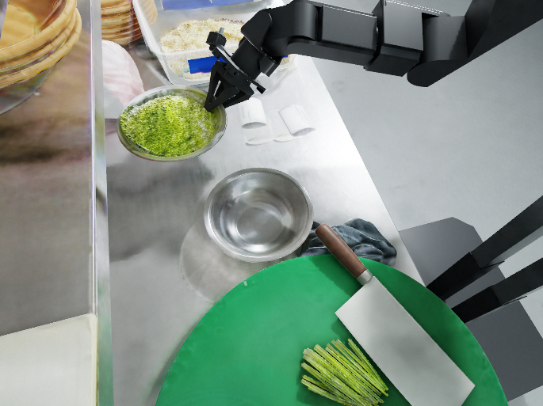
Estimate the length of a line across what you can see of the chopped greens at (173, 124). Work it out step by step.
Actual size ≈ 15.2 cm
Edges: (127, 138), (210, 114)
Size in pixels = sqrt((210 - 127)^2 + (138 - 114)^2) = 86 px
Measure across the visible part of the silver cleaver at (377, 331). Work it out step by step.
Actual size ≈ 8.7 cm
Edges: (361, 346), (404, 308)
Size in pixels = sqrt((404 - 361)^2 + (346 - 308)^2) = 57 px
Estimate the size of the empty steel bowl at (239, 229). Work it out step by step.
Actual size ≈ 18.9 cm
Edges: (203, 214), (313, 214)
Size in pixels = 313 - 203 = 110 px
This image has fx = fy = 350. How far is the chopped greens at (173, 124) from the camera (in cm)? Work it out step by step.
Distance = focal length * actual size / size in pixels = 350 * 15.2 / 86 = 61.9 cm
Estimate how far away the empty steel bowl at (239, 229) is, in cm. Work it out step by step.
Distance = focal length * actual size / size in pixels = 350 * 18.9 / 110 = 60.1 cm
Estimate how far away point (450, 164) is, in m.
1.865
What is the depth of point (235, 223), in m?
0.648
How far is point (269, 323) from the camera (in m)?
0.498
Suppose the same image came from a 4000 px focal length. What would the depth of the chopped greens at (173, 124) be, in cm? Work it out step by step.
Distance = focal length * actual size / size in pixels = 4000 * 15.2 / 86 = 707.0 cm
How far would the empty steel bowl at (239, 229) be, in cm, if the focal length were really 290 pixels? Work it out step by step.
Distance = focal length * actual size / size in pixels = 290 * 18.9 / 110 = 49.8 cm
